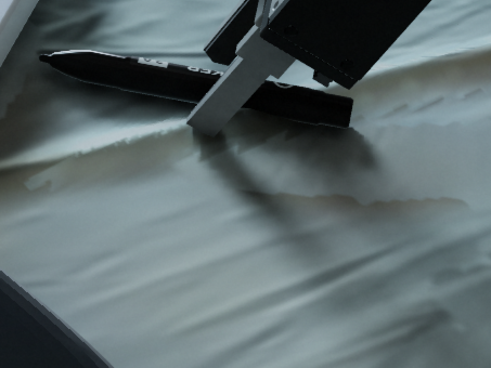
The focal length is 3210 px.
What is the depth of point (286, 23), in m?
1.25
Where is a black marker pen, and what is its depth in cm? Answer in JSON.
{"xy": [150, 80], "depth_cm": 136.4}
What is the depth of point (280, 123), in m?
1.37
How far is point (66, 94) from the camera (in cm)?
136.8
